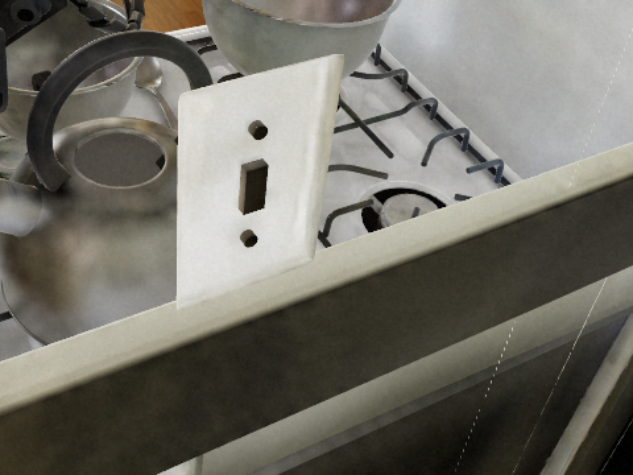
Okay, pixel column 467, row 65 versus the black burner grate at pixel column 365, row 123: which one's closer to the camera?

The black burner grate at pixel column 365, row 123

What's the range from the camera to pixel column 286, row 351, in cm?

47.3 centimetres

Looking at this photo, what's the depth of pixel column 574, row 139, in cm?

103.9 centimetres

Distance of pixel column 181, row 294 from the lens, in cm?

41.7 centimetres

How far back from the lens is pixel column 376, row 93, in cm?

111.4 centimetres

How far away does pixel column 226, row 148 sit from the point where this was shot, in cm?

37.2 centimetres

